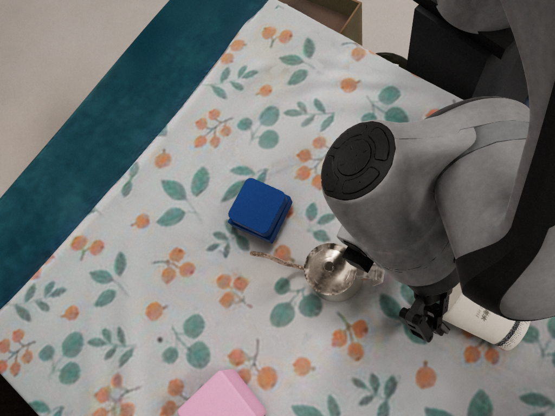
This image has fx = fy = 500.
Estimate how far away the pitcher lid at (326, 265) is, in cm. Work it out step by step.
Physical span ≈ 6.5 cm
Endpoints: (316, 246), (341, 293)
Apparent span = √((341 − 316)² + (293 − 246)²) = 53 px
Distance = focal length × physical span / apparent span = 500 × 6.5 / 53 = 61.3 cm
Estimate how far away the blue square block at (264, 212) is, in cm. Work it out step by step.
Physical span ≈ 7.6 cm
Endpoints: (235, 198), (283, 221)
Apparent span = √((283 − 235)² + (221 − 198)²) = 53 px
Distance = focal length × physical span / apparent span = 500 × 7.6 / 53 = 71.7 cm
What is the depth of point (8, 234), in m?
0.797
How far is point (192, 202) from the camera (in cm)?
75.6
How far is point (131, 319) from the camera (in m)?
0.721
